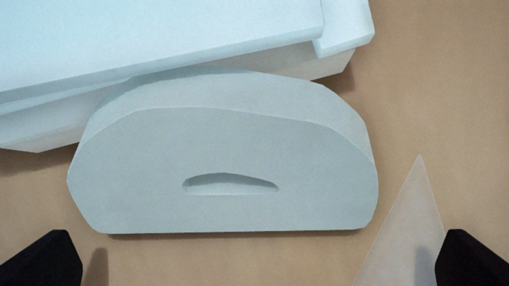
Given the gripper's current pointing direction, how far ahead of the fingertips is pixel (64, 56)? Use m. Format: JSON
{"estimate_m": 0.011}
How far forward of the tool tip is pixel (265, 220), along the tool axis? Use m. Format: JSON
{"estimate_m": 0.010}
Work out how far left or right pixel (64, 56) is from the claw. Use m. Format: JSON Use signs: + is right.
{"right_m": -0.036}
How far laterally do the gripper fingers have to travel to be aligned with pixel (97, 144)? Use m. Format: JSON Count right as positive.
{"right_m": -0.033}
